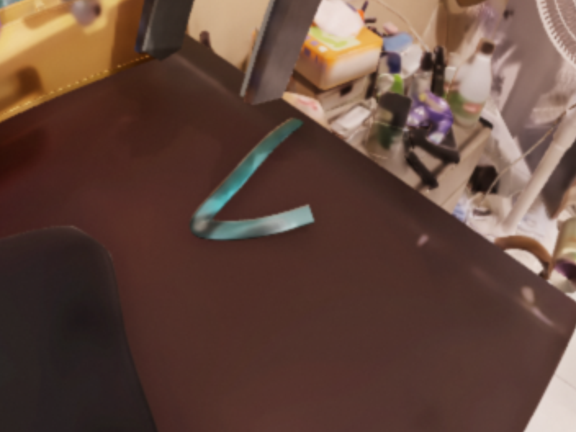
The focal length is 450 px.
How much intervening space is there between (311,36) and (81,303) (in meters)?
0.522

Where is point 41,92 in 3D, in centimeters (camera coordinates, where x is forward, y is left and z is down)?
(27.4, 17.3, -7.9)

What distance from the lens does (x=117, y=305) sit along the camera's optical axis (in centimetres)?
18.5

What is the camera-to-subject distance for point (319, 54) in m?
0.582

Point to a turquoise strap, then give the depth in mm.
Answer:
(205, 220), 222 mm

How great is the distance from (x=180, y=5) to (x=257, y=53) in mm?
56

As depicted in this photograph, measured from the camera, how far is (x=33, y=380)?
0.511 feet

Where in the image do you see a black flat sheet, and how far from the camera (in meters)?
(20, 375), 0.156 meters

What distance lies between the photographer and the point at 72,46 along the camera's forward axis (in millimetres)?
267

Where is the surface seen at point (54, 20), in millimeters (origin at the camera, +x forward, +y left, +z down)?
(246, 154, -117)

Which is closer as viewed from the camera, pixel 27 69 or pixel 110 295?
pixel 110 295

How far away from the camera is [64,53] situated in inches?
10.49

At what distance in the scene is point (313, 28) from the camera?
2.021ft

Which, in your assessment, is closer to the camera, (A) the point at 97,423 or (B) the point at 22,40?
(A) the point at 97,423

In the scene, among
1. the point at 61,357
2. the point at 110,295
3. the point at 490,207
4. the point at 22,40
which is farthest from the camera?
the point at 490,207

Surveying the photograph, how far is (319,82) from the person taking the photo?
610 millimetres

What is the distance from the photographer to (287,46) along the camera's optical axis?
0.523 feet

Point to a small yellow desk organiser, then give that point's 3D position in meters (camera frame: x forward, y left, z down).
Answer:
(23, 48), at (0.244, 0.174, -0.099)

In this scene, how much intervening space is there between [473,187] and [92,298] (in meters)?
1.256

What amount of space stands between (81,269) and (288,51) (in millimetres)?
129
